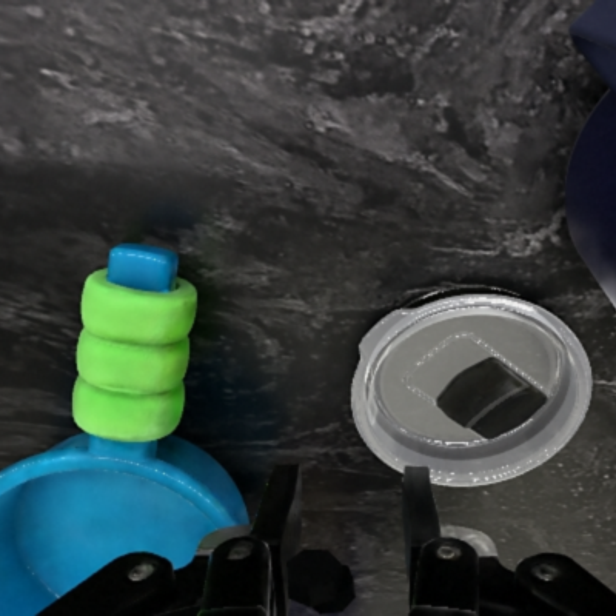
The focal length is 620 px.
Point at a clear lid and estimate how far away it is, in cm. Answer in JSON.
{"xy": [421, 374], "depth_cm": 24.1}
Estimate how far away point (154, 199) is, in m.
0.21
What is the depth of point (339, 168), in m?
0.21
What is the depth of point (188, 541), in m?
0.27
